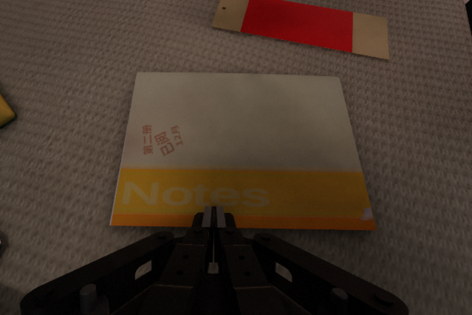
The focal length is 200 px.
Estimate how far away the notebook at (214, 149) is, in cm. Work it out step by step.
Physical span ≈ 21.1 cm
Opposite edges: (123, 148), (357, 152)
Span in the image = √((357 - 123)² + (152 - 148)²) = 234 px
Depth = focal length × physical span / span in the image = 200 × 21.1 / 234 = 18.0 cm
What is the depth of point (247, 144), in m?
0.183
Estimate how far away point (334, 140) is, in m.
0.185
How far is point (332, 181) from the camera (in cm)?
17.2
